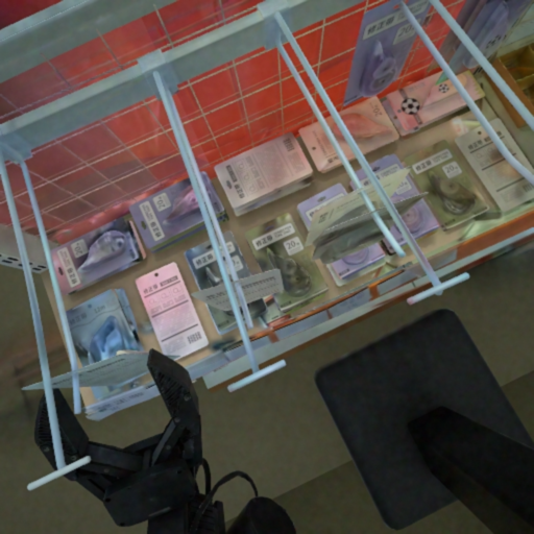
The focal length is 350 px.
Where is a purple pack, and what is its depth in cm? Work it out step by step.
Pixel: (89, 264)
Opposite edges: (82, 234), (103, 276)
Apparent size = sqrt((103 - 82)^2 + (276 - 234)^2) = 47 px
True size: about 8.8 cm
Depth = focal length * true size / apparent size = 350 * 8.8 / 47 = 65.5 cm
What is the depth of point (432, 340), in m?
1.232
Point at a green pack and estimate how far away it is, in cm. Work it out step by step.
Pixel: (289, 260)
Opposite edges: (267, 222), (305, 301)
Apparent size = sqrt((305 - 267)^2 + (301 - 222)^2) = 88 px
True size: about 14.9 cm
Depth = focal length * true size / apparent size = 350 * 14.9 / 88 = 59.3 cm
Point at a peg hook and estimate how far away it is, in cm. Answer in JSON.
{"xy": [522, 168], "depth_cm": 29.5}
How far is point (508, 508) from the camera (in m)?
0.643
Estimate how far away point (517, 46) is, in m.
0.631
